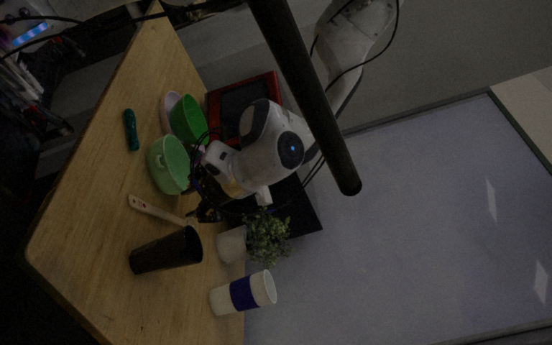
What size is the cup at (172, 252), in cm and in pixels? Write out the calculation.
True span: about 14.3 cm
Edges: (132, 271), (200, 241)
Apparent span = sqrt((200 - 132)^2 + (271 - 241)^2) = 74 px
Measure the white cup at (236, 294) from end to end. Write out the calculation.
True span: about 17.6 cm
Edges: (209, 301), (275, 285)
Apparent span = sqrt((275 - 209)^2 + (301 - 285)^2) = 68 px
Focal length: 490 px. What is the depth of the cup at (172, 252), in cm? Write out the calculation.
Depth = focal length * true span / apparent span = 490 * 14.3 / 74 = 94.7 cm
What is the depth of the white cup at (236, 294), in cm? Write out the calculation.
Depth = focal length * true span / apparent span = 490 * 17.6 / 68 = 126.8 cm
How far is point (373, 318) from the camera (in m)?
1.376
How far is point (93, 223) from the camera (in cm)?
88.5
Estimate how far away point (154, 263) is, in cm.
93.7
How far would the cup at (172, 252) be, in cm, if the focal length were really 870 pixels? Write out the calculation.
Depth = focal length * true span / apparent span = 870 * 14.3 / 74 = 168.1 cm
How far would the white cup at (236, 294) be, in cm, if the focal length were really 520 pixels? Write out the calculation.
Depth = focal length * true span / apparent span = 520 * 17.6 / 68 = 134.6 cm
